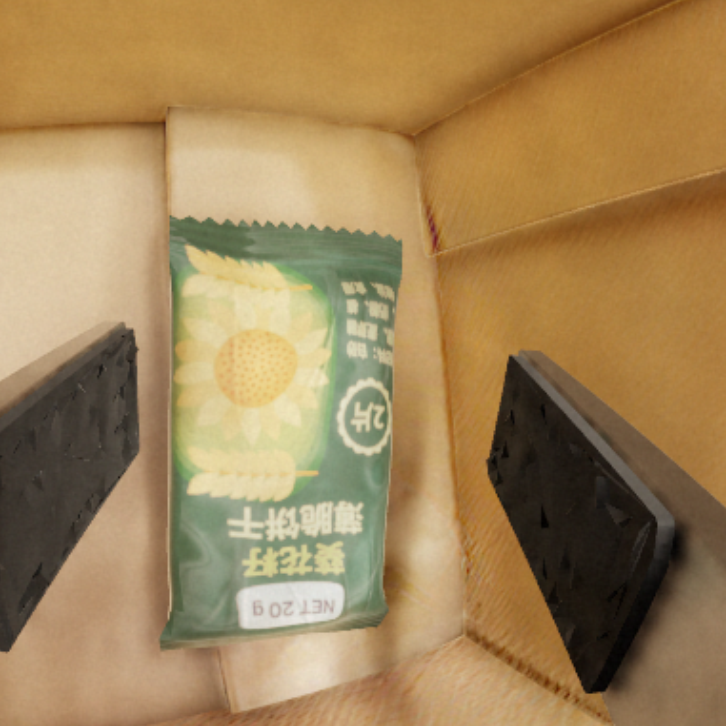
In camera coordinates, the dark green cracker packet at x=269, y=366 has a depth of 0.11 m.
In camera coordinates, the surface at x=505, y=212 has a depth of 0.12 m.
In camera coordinates, the surface at x=107, y=269 has a depth of 0.11 m.
In camera coordinates, the surface at x=452, y=515 has a depth of 0.15 m.
In camera coordinates, the surface at x=20, y=21 has a depth of 0.07 m.
In camera coordinates, the surface at x=578, y=475 has a depth of 0.06 m.
Of the two, the surface at x=109, y=422 and the surface at x=557, y=359, the one nearest the camera is the surface at x=109, y=422.
The 3D distance between the surface at x=20, y=21 and the dark green cracker packet at x=269, y=366 comes to 0.08 m.
